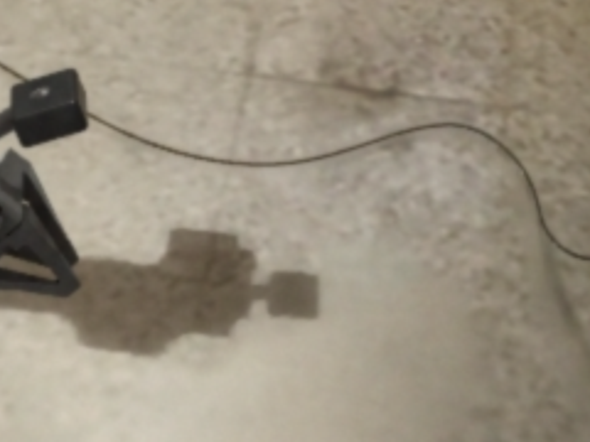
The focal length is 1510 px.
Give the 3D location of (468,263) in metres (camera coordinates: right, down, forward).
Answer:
(0.183, 0.046, 1.596)

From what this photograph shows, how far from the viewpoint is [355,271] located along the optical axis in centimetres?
158.5

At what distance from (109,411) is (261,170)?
34.2 centimetres

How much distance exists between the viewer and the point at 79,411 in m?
1.47

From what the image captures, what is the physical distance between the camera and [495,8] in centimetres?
184.7

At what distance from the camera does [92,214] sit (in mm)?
1619

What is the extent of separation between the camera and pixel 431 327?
5.061 ft

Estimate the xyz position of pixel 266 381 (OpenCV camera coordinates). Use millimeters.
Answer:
(-28, 159, 1495)

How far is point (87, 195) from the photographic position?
163.6cm

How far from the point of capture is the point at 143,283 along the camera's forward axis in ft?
5.13

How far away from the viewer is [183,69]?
1760 millimetres

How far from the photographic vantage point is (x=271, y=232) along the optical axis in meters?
1.61

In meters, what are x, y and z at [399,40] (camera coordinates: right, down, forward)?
(0.125, -0.216, 1.805)

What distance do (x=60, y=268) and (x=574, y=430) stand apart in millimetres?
680
